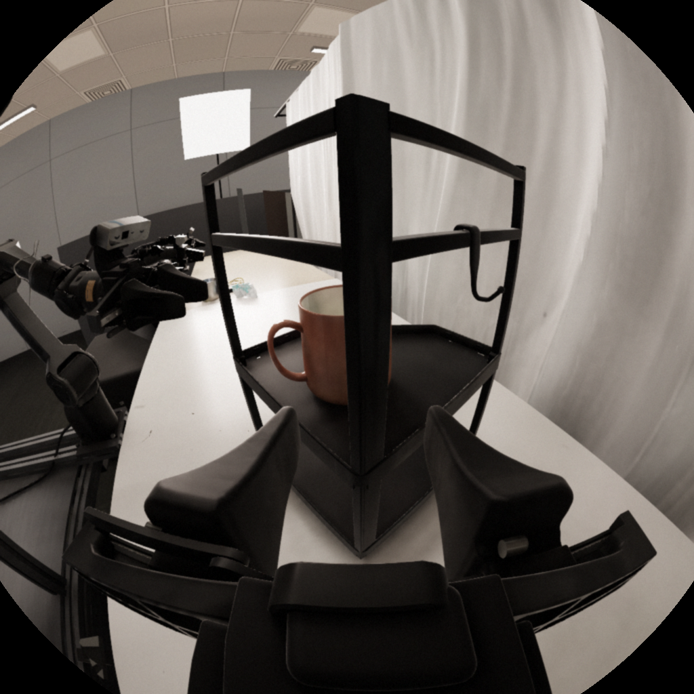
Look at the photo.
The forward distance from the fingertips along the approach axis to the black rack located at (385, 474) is 5.3 centimeters.
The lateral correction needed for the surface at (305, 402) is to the left.
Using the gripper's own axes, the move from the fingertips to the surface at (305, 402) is 5.0 centimeters to the left, 6.9 centimeters down and 12.9 centimeters forward.
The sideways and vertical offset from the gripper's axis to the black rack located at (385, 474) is 2.0 centimeters to the right and 8.6 centimeters down.
